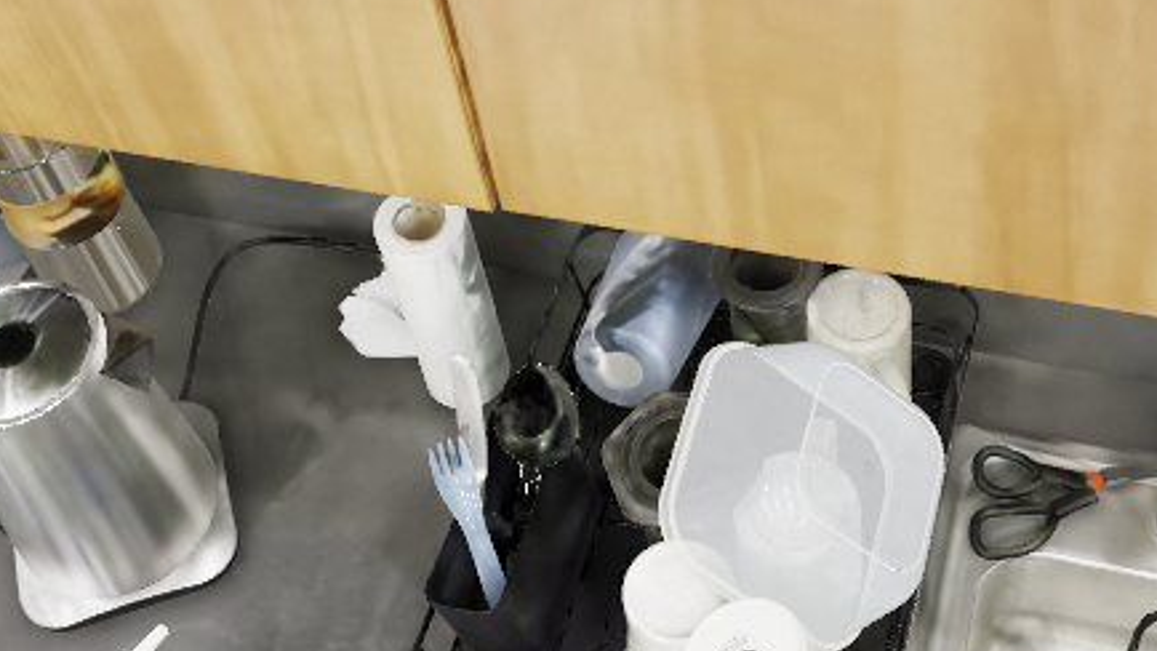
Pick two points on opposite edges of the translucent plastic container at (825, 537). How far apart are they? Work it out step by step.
Actual span ≈ 17.5 cm
Opposite edges: (682, 420), (927, 552)
Apparent span = sqrt((927 - 682)^2 + (552 - 420)^2) = 278 px
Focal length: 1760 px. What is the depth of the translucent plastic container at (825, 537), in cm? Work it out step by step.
Depth = focal length * actual span / apparent span = 1760 * 17.5 / 278 = 110.8 cm
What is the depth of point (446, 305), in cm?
127.7
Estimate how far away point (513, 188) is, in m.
0.840
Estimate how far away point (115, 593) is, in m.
1.285
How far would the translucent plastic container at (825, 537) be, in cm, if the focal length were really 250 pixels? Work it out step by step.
Depth = focal length * actual span / apparent span = 250 * 17.5 / 278 = 15.7 cm
